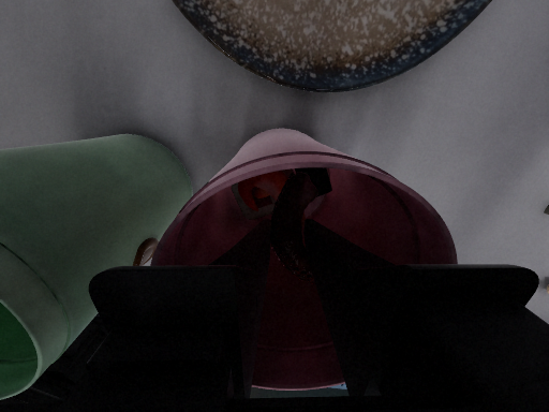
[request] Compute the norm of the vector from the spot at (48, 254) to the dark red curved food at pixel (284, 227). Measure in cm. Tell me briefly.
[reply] Looks like 9.9 centimeters.
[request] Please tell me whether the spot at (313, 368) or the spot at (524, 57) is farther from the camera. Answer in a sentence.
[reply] The spot at (524, 57) lies farther out.
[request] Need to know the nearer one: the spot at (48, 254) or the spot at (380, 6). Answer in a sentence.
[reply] It looks like the spot at (48, 254) is nearer.
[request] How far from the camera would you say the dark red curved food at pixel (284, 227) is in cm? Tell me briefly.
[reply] Depth: 10.4 centimeters.
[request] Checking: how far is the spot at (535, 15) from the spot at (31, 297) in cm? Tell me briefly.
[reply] Around 36.5 centimeters, point to point.
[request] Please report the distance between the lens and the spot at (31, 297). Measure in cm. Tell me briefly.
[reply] Somewhere near 7.1 centimeters.
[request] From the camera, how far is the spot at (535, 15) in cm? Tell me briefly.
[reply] 16.0 centimeters or so.
